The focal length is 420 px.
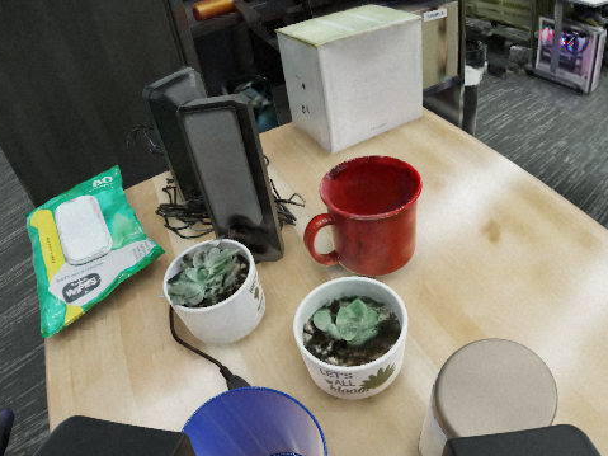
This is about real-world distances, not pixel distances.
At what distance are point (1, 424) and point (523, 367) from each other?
0.713 metres

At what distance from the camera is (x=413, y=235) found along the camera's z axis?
36.6cm

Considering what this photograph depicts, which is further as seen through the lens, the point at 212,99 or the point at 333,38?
the point at 333,38

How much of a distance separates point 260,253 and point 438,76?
1072 mm

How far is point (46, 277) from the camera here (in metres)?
0.405

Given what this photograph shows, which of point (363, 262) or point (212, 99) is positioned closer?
point (212, 99)

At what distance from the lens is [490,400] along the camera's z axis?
0.599 feet

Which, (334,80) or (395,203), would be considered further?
(334,80)

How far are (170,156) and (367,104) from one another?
25.9 cm

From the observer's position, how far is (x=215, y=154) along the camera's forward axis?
1.129ft

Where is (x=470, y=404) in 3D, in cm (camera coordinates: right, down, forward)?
(8.2, 8.8, 18.4)

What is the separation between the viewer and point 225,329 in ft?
1.094

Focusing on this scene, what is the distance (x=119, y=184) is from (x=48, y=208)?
105 millimetres

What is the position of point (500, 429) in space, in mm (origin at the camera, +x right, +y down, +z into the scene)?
(95, 98, 170)

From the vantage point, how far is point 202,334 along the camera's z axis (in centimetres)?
34.0

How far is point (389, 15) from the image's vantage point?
0.496m

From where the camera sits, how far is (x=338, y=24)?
493 millimetres
